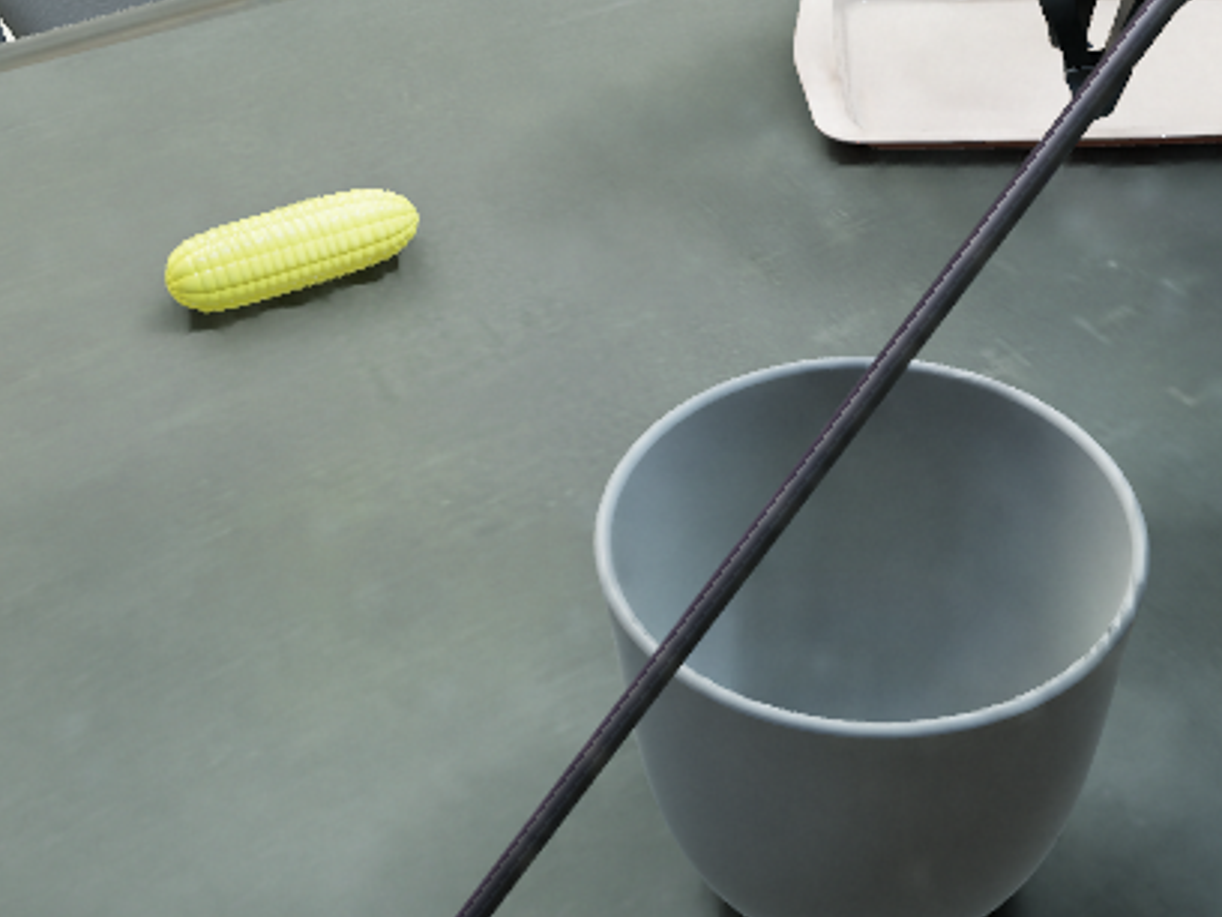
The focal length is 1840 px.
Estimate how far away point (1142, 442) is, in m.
0.608
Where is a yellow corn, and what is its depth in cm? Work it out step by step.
Position in the image: (280, 259)
Opposite edges: (168, 285), (415, 210)
Size in the image = √((415 - 168)² + (285 - 210)²) = 258 px
Actual size ≈ 9.2 cm
Distance from the camera = focal length × actual size / size in the image = 1840 × 9.2 / 258 = 65.6 cm
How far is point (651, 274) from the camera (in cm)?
68.4
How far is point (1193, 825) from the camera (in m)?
0.488
